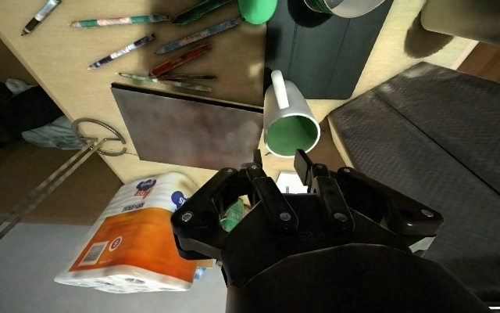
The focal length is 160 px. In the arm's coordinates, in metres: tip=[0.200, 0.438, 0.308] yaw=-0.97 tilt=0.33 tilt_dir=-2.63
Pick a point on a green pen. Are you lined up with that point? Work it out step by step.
Green pen: pixel (196, 9)
Where the gripper would land: (267, 79)
Error right in the image ≈ -0.126 m
Error up in the image ≈ 0.106 m
Image right, in the arm's axes = (cos(yaw), sin(yaw)) = (cos(-0.97), sin(-0.97)) = (0.565, -0.825)
Image up, in the arm's axes = (-sin(yaw), cos(yaw)) = (0.825, 0.565)
Move = error right × image right + error up × image up = -0.126 × (0.565, -0.825) + 0.106 × (0.825, 0.565) = (0.016, 0.164) m
Goal = tip + move = (0.200, 0.438) + (0.016, 0.164) = (0.216, 0.602) m
Length of the move = √(0.016² + 0.164²) = 0.165 m
Lined up (within 0.02 m)? 0.165 ≥ 0.02, so no
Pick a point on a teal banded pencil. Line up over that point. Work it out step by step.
Teal banded pencil: pixel (121, 20)
Where the gripper would land: (267, 79)
Error right in the image ≈ -0.260 m
Error up in the image ≈ 0.090 m
Image right, in the arm's axes = (cos(yaw), sin(yaw)) = (cos(-0.97), sin(-0.97)) = (0.565, -0.825)
Image up, in the arm's axes = (-sin(yaw), cos(yaw)) = (0.825, 0.565)
Move = error right × image right + error up × image up = -0.260 × (0.565, -0.825) + 0.090 × (0.825, 0.565) = (-0.073, 0.265) m
Goal = tip + move = (0.200, 0.438) + (-0.073, 0.265) = (0.127, 0.703) m
Length of the move = √((-0.073)² + 0.265²) = 0.275 m
Lined up before moving (within 0.02 m)? 0.275 ≥ 0.02, so no
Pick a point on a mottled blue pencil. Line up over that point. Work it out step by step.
Mottled blue pencil: pixel (201, 34)
Where the gripper would land: (267, 79)
Error right in the image ≈ -0.124 m
Error up in the image ≈ 0.073 m
Image right, in the arm's axes = (cos(yaw), sin(yaw)) = (cos(-0.97), sin(-0.97)) = (0.565, -0.825)
Image up, in the arm's axes = (-sin(yaw), cos(yaw)) = (0.825, 0.565)
Move = error right × image right + error up × image up = -0.124 × (0.565, -0.825) + 0.073 × (0.825, 0.565) = (-0.010, 0.144) m
Goal = tip + move = (0.200, 0.438) + (-0.010, 0.144) = (0.190, 0.582) m
Length of the move = √((-0.010)² + 0.144²) = 0.144 m
Lined up before moving (within 0.02 m)? 0.144 ≥ 0.02, so no
